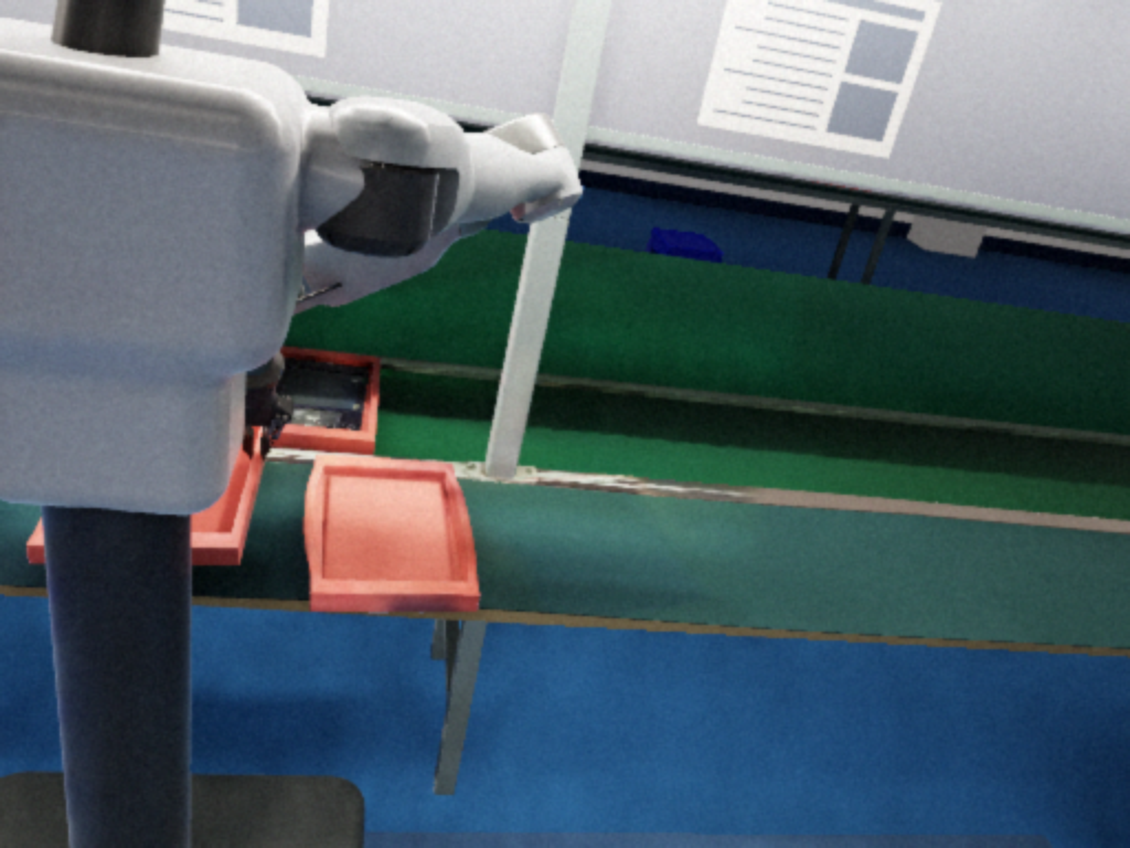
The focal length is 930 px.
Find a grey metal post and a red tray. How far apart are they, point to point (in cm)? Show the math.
Grey metal post: pixel (526, 336), depth ≈ 139.4 cm
Red tray: pixel (369, 513), depth ≈ 133.4 cm
Gap across the image ≈ 34.2 cm
Depth gap = 139.4 − 133.4 = 6.0 cm
Total distance = √(gap across the image² + depth gap²) = √(34.2² + 6.0²) = 34.7 cm
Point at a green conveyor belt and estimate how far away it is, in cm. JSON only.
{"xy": [892, 469], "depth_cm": 183.8}
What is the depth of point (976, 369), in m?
2.463
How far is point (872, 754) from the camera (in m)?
2.174
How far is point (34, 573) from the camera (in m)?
1.117
